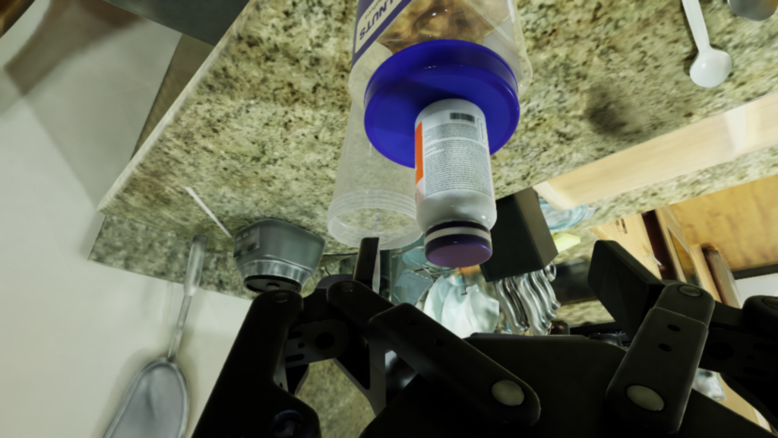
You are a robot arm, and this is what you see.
If we only count the gripper's forward direction, how far is the bottle near (444, 157) from the fingertips? (Unit: metres) Just the number.

0.078

Is the spot at pixel (432, 63) inside 0.1 meters of the manipulator's finger tips?

No

Say the move that gets the fingers lined up with the bottle near (444, 157). (Unit: metres) Just the number. Positive means right and down.

[-0.010, -0.023]

Which way is the spot at pixel (294, 131) from the gripper, left or right?

left

In the gripper's frame of reference, is the spot at pixel (489, 139) up or down from the jaws' axis, and how much? (Unit: metres) Just the number. Count down as positive.

-0.023

